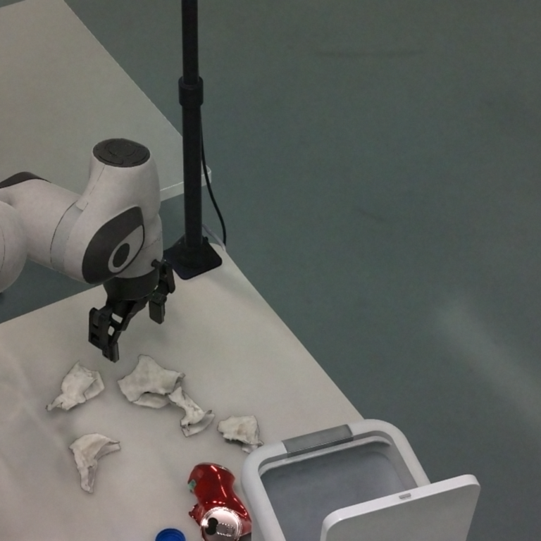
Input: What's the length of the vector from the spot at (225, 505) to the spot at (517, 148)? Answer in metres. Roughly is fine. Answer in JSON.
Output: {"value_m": 2.0}
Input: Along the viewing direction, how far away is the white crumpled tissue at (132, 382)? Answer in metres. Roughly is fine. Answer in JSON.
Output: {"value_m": 2.0}
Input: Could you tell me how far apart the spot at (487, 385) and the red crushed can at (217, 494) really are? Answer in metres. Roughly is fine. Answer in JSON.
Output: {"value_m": 1.3}
